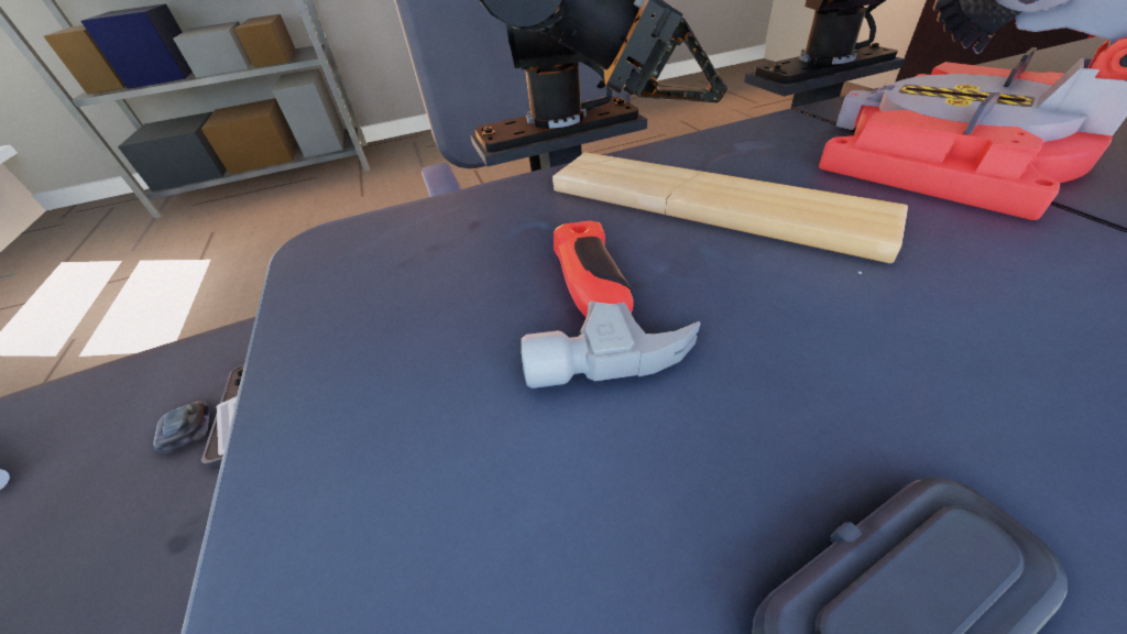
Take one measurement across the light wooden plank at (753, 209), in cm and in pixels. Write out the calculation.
Actual size ≈ 28.4 cm
Edge pixels: (552, 176), (903, 234)
Apparent size = sqrt((903 - 552)^2 + (234 - 176)^2) = 356 px
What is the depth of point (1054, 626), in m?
0.156
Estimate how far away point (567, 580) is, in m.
0.180
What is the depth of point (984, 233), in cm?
32.6
